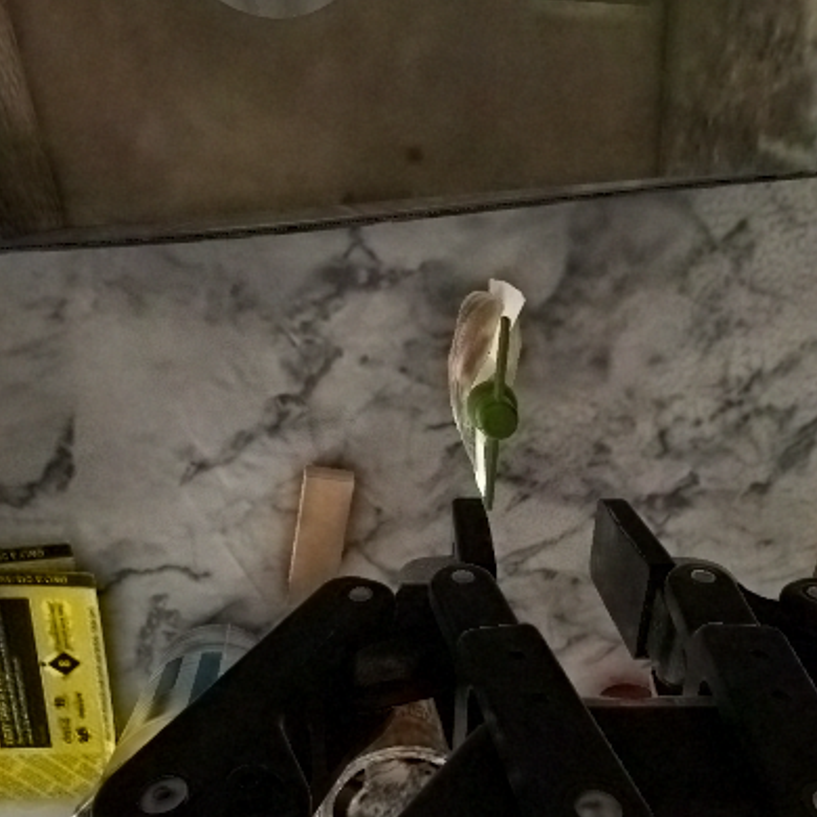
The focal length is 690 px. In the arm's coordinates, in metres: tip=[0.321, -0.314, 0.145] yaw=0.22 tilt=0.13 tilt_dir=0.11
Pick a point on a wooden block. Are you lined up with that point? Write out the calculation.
Wooden block: pixel (332, 510)
Going straight down, the gripper lands at: (420, 361)
Offset right in the picture ≈ -0.047 m
Offset up in the picture ≈ -0.072 m
Picture right, in the arm's axes = (cos(yaw), sin(yaw)) = (cos(0.22), sin(0.22)) = (0.976, 0.218)
Picture up, in the arm's axes = (-sin(yaw), cos(yaw)) = (-0.218, 0.976)
Move = offset right * picture right + offset up * picture up = -0.047 * (0.976, 0.218) + (-0.072) * (-0.218, 0.976) = (-0.030, -0.081) m
Target = tip + move = (0.321, -0.314) + (-0.030, -0.081) = (0.291, -0.395) m
Length of the move = sqrt((-0.030)^2 + (-0.081)^2) = 0.086 m
Lined up (within 0.02 m)? 0.086 >= 0.02, so no
